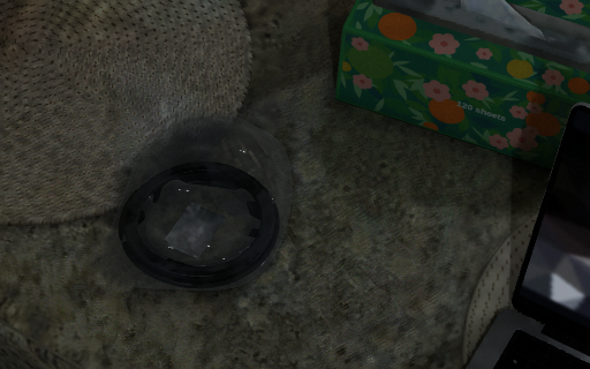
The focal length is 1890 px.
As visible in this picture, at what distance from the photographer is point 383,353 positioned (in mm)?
1467

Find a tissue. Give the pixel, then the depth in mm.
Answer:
[505,15], 1559 mm

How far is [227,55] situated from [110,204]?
19.2 centimetres

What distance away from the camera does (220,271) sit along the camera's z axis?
4.856ft

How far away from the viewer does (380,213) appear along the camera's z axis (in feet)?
5.094

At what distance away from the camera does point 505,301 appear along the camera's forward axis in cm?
149.7

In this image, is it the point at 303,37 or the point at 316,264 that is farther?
the point at 303,37

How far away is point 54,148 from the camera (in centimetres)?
156.8

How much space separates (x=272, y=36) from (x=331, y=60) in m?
0.058

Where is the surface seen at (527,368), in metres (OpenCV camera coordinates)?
(0.178, 0.141, 1.448)

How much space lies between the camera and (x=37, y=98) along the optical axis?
160.1cm

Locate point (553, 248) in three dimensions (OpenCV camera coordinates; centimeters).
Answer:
(19.6, 4.9, 143.2)

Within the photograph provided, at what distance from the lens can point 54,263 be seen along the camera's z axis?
1.503 meters

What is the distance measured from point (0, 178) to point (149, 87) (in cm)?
15.7

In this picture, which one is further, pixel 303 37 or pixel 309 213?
pixel 303 37

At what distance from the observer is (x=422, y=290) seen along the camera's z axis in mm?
1507

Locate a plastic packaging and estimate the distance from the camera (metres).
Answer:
(226, 173), 1.534 metres

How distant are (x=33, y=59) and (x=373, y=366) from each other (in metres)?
0.415
